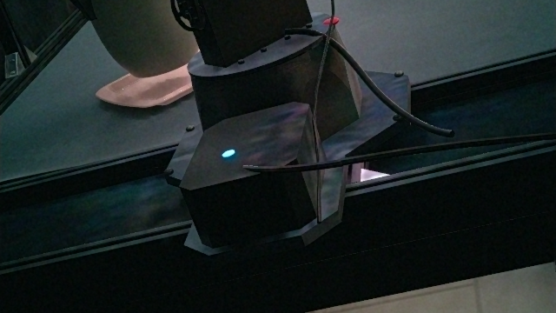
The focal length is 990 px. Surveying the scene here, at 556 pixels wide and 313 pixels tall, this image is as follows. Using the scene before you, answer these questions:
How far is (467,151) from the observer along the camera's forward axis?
0.737 metres

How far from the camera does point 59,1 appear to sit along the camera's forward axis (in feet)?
5.141

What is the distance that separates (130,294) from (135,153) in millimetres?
190

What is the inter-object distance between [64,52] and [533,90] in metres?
0.817

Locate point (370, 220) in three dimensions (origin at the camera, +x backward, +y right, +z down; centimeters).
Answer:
(-69.2, 6.5, 4.5)

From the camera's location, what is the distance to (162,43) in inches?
40.97

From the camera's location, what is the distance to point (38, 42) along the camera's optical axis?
146.8cm

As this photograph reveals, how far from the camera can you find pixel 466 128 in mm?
775

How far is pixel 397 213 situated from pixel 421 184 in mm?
28

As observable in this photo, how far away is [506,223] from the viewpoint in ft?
2.376

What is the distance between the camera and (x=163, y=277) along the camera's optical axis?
730 millimetres

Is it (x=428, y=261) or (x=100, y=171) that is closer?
(x=428, y=261)

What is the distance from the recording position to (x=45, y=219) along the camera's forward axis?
874 millimetres

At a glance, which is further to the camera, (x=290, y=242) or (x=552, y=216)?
(x=552, y=216)

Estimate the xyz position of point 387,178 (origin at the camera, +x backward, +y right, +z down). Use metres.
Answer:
(-0.692, 0.076, 0.015)

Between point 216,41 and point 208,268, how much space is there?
0.564 feet

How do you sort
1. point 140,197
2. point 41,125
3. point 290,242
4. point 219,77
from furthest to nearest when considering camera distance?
point 41,125, point 140,197, point 219,77, point 290,242

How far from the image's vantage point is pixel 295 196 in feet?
2.098

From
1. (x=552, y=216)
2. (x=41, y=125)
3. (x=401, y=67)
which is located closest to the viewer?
(x=552, y=216)

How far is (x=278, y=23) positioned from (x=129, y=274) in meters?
0.226

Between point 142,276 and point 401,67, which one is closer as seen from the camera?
point 142,276

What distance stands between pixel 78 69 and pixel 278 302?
642 mm

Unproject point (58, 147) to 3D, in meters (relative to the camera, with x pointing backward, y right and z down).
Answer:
(-1.043, -0.231, -0.010)
